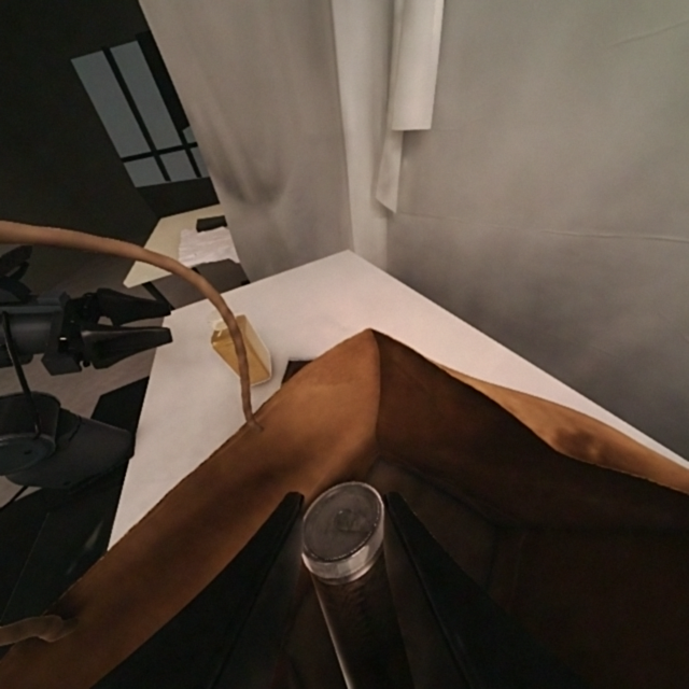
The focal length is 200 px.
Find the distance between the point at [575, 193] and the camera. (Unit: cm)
approx. 40.9 cm
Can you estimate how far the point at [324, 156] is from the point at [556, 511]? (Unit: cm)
approx. 93.6 cm
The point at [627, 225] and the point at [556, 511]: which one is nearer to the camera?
the point at [556, 511]
